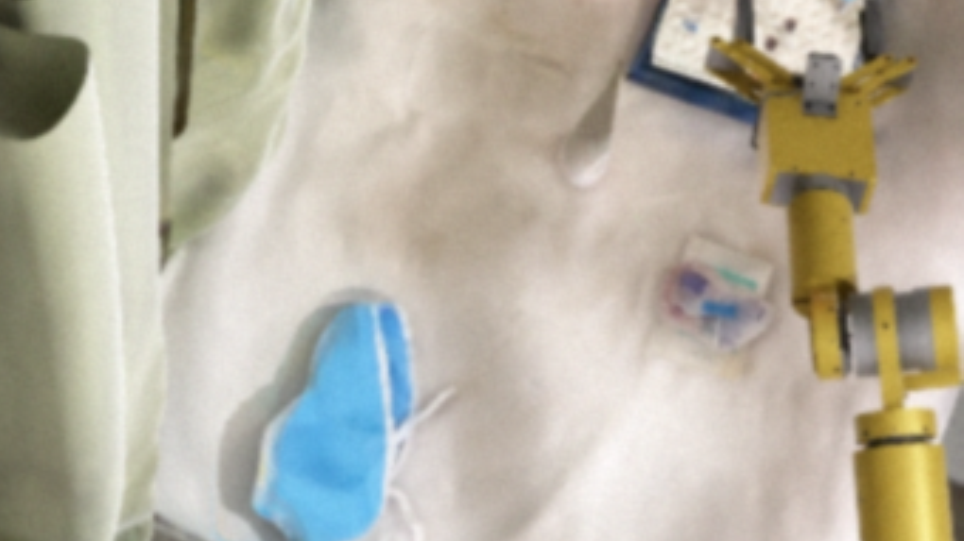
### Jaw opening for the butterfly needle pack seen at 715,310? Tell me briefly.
roughly 0.05 m

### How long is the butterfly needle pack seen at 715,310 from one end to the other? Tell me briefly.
Somewhere around 0.09 m.

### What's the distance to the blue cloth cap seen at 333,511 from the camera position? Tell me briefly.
Around 2.66 m.

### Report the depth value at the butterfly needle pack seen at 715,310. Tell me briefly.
2.75 m, roughly.

